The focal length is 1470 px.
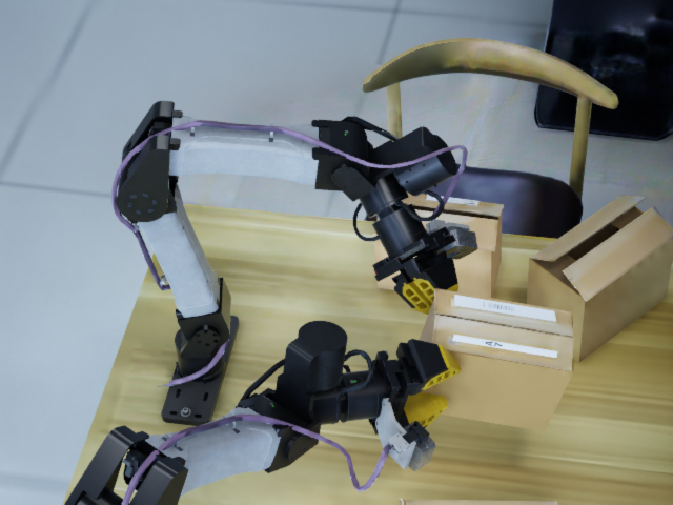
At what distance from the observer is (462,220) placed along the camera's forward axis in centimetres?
210.0

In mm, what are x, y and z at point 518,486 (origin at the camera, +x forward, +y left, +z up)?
(1941, -241, -309)

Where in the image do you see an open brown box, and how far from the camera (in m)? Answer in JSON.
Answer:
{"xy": [625, 253], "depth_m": 2.041}

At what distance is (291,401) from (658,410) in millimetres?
601

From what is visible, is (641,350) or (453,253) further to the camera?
(641,350)

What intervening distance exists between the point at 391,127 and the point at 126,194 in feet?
3.451

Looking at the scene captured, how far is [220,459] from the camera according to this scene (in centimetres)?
155.4

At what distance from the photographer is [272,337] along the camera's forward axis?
214.1cm

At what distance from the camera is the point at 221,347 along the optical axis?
2.047m

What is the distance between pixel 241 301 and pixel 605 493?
2.007ft

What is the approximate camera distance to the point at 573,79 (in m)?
2.605

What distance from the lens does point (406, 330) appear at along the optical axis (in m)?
2.141

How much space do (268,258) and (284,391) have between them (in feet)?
1.944

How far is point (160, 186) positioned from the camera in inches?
70.33

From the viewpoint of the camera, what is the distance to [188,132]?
1.776 metres

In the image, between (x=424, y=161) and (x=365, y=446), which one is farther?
(x=365, y=446)

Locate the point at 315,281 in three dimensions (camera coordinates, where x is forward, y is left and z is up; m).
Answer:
(2.217, 0.031, -0.044)

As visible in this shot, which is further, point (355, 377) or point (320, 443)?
point (320, 443)

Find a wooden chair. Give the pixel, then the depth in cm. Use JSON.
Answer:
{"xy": [550, 207], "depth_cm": 273.1}
